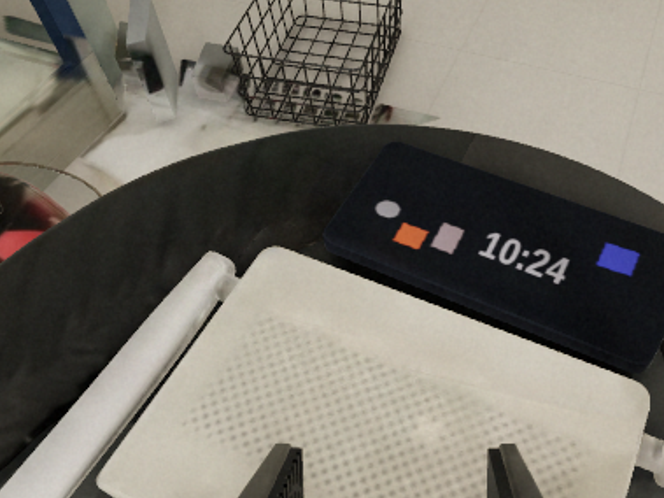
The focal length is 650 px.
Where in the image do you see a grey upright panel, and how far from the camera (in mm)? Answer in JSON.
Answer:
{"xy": [153, 53], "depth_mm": 933}

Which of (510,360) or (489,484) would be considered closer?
(489,484)

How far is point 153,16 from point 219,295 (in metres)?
0.81

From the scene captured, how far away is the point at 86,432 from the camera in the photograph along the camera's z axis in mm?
223

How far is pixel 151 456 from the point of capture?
8.23 inches

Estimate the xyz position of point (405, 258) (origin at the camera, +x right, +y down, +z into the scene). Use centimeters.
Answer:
(3.1, 0.4, 26.9)

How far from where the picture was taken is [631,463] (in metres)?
0.19

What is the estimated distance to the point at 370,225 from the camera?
28.2 centimetres

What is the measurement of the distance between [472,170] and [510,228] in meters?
0.04

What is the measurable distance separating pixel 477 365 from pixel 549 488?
0.05 metres

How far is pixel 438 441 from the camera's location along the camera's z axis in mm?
201

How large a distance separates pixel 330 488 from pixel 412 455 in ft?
0.09

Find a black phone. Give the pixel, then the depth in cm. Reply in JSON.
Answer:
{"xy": [410, 193], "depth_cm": 29.0}

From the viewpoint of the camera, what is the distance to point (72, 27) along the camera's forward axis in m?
0.91

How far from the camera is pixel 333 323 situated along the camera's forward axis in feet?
0.77

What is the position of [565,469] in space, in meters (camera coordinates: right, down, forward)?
(0.072, 0.068, 0.190)

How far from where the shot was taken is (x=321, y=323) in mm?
234

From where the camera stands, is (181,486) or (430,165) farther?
(430,165)
